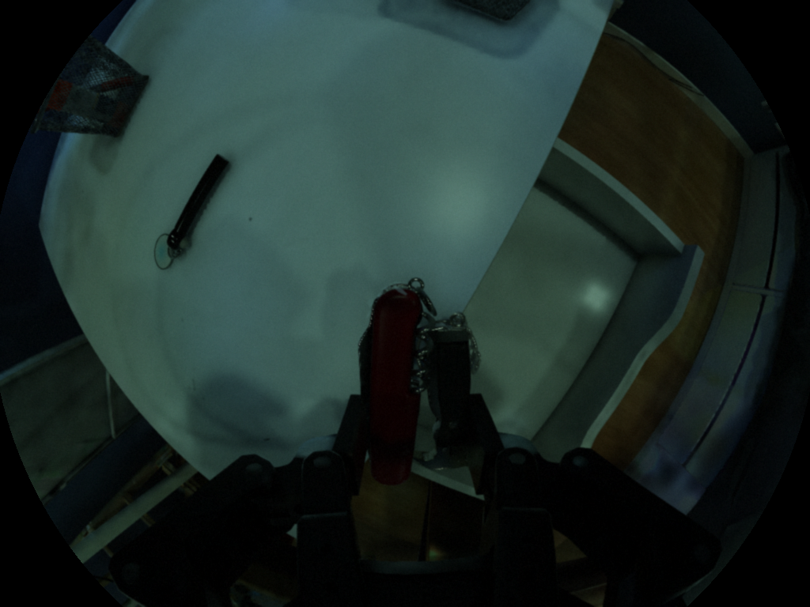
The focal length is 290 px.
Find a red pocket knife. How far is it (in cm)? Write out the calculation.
Pixel: (402, 399)
Edge pixels: (359, 380), (429, 380)
Apparent size = 429 − 359 = 70 px
True size ≈ 2.6 cm
Distance from the camera = focal length × true size ÷ apparent size = 290 × 2.6 ÷ 70 = 10.8 cm
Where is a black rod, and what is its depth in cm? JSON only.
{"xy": [161, 250], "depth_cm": 15.3}
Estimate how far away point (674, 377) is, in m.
0.803
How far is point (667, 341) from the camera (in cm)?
79.2
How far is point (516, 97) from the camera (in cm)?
11.9
